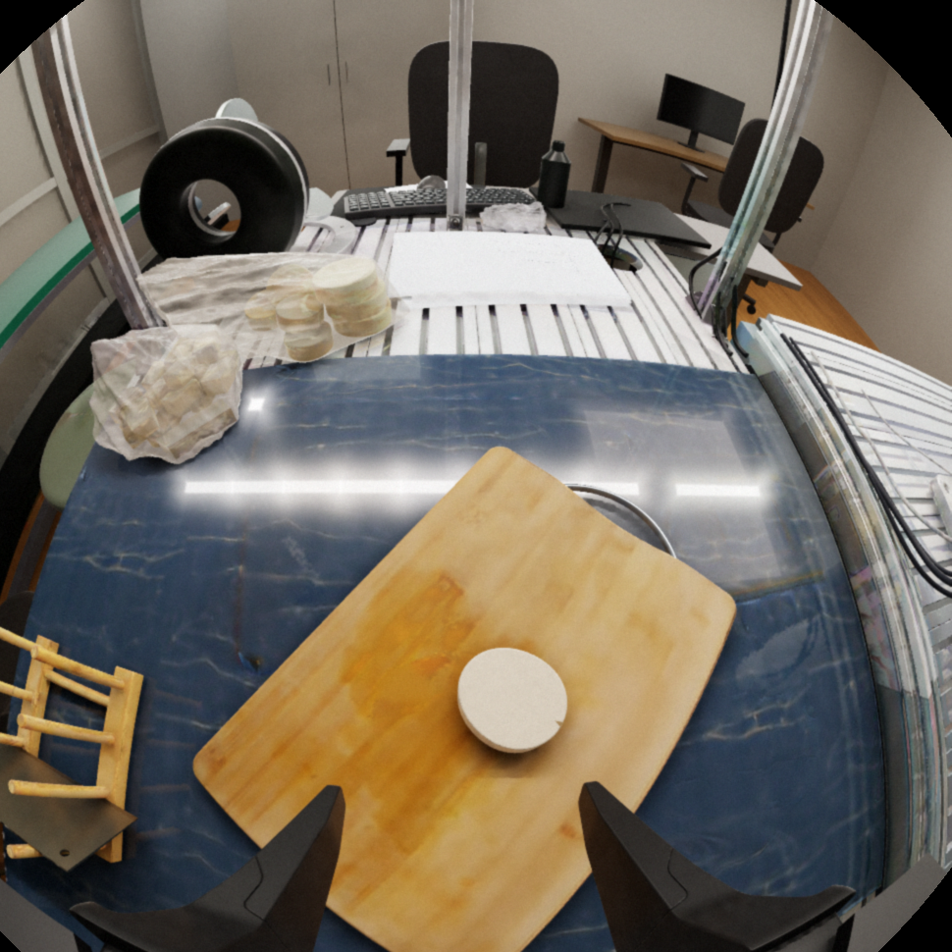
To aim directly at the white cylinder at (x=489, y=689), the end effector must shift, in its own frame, down.
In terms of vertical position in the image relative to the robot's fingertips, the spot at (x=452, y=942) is further down.
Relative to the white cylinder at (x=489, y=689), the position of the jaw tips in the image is lower.
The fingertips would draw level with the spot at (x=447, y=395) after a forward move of 32.7cm.
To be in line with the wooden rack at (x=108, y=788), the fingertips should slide 24.6cm to the left.
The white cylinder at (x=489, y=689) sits 12.8cm from the gripper's fingertips.
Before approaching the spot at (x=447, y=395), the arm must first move 0.6cm to the left and 12.5cm up.
